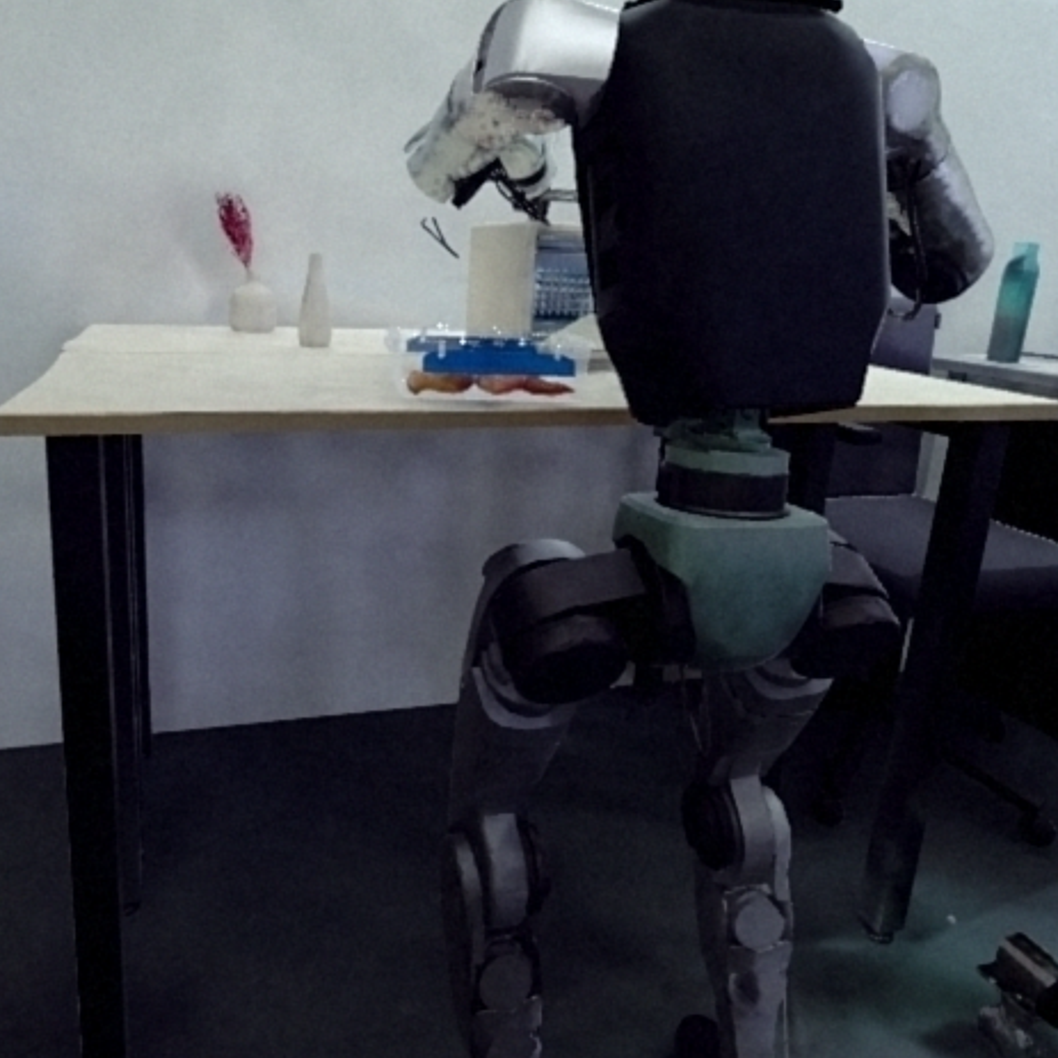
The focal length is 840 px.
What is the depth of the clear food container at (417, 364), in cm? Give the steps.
True span ≈ 19.2 cm
Opposite edges: (393, 361), (587, 365)
Span in pixels = √((587 - 393)² + (365 - 361)²) = 194 px
Distance = focal length × true span / span in pixels = 840 × 19.2 / 194 = 83.1 cm
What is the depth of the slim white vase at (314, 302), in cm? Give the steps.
True span ≈ 13.1 cm
Opposite edges: (314, 253), (314, 347)
Span in pixels = 347 - 253 = 94 px
Distance = focal length × true span / span in pixels = 840 × 13.1 / 94 = 117.1 cm
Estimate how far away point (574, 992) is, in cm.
108.8
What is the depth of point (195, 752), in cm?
155.9
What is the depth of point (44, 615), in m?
1.51
